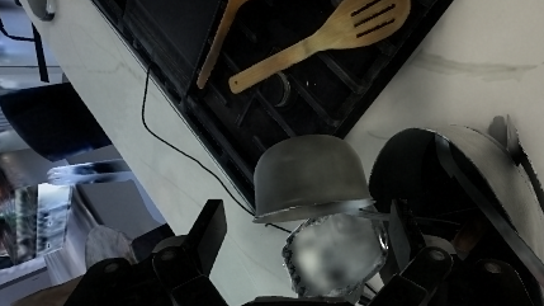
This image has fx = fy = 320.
(1) how far away is point [344, 15] from the camera in this shot
(in cm) Answer in a sentence.
Solution: Point [344, 15] sits 36.6 centimetres from the camera.
(2) Please tell me the depth of the black stovetop grate at pixel [384, 55] as seen from the camera. (in cm) Answer in a sentence.
Solution: The distance between the lens and the black stovetop grate at pixel [384, 55] is 36.1 centimetres.
(3) I'd like the distance from the camera to the slotted wooden turner at pixel [330, 33]. (in cm) Answer in a sentence.
Solution: The estimated depth of the slotted wooden turner at pixel [330, 33] from the camera is 38.3 centimetres.
